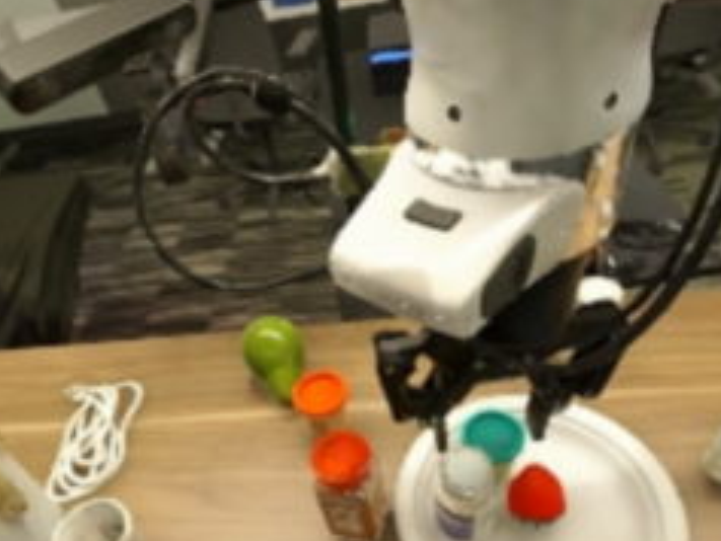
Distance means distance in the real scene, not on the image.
The point at (95, 427) lies at a distance from the point at (354, 411) of about 27.1 cm.
The point at (159, 363) lies at a distance from the point at (165, 348) of about 2.4 cm.
The point at (38, 423) lies at a distance from the point at (74, 241) of about 75.4 cm.
The camera is separated from the point at (165, 348) by 62.1 cm.
The camera sees the point at (74, 241) at a depth of 121.2 cm.
Of the point at (661, 512) and the point at (354, 411), the one with the larger depth is the point at (354, 411).
